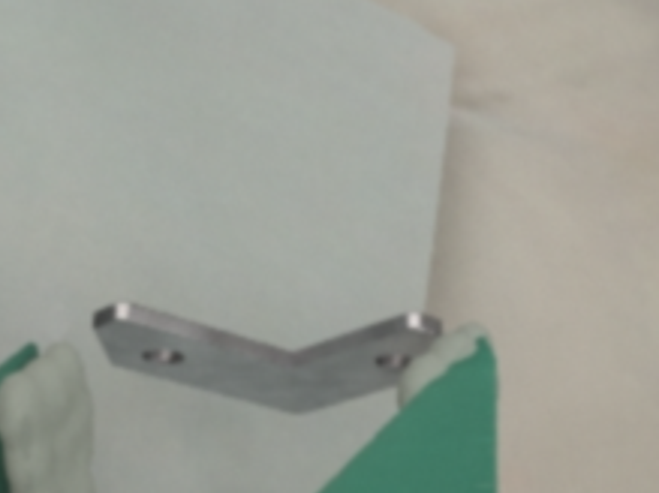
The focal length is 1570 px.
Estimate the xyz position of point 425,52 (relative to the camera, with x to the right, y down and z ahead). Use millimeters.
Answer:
(18, -36, 292)

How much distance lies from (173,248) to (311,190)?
0.103ft

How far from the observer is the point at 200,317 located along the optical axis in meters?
0.226

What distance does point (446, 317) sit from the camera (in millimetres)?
275

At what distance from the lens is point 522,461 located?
26.4 cm

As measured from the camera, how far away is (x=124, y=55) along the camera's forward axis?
25.1 centimetres

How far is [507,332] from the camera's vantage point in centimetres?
28.1

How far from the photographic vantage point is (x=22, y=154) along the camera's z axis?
0.746 feet

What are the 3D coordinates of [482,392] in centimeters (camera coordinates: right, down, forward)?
(1.4, 1.4, 14.5)

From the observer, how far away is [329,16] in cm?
28.4

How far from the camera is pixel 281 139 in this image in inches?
10.14

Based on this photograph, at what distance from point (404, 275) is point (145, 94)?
0.164 feet

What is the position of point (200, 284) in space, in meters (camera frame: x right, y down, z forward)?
(-0.019, 0.005, 0.230)

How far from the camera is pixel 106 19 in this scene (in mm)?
253
